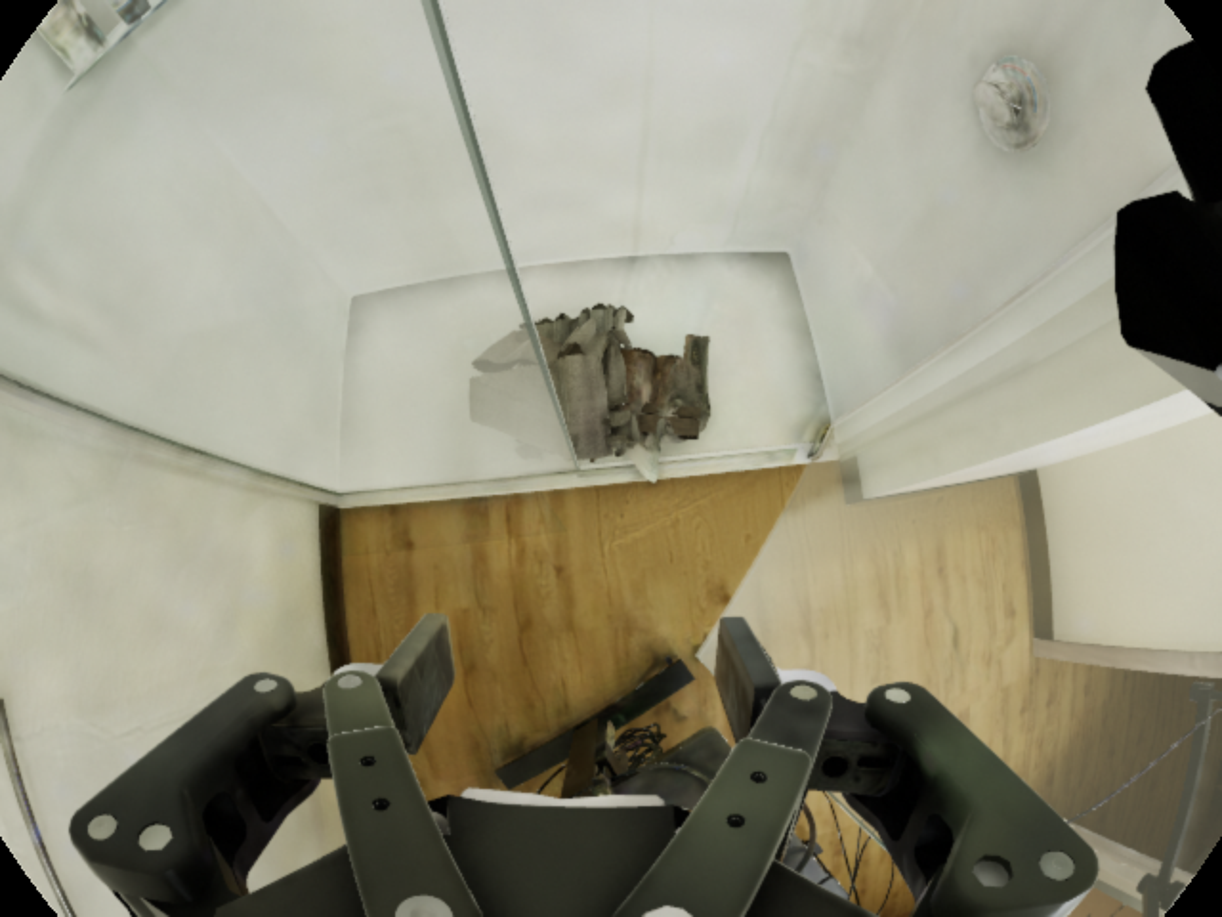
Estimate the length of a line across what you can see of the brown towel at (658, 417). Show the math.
Real span ≈ 33.6 cm
Edge pixels: (658, 355), (658, 477)
Span in pixels = 477 - 355 = 122 px
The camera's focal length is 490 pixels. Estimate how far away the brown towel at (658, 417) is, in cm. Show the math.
Depth = focal length · real span / span in pixels = 490 · 33.6 / 122 = 135.0 cm
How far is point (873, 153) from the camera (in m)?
0.920
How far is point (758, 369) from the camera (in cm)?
143.7
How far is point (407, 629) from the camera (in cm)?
129.0
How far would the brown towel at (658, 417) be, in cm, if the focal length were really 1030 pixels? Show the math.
Depth = focal length · real span / span in pixels = 1030 · 33.6 / 122 = 283.7 cm
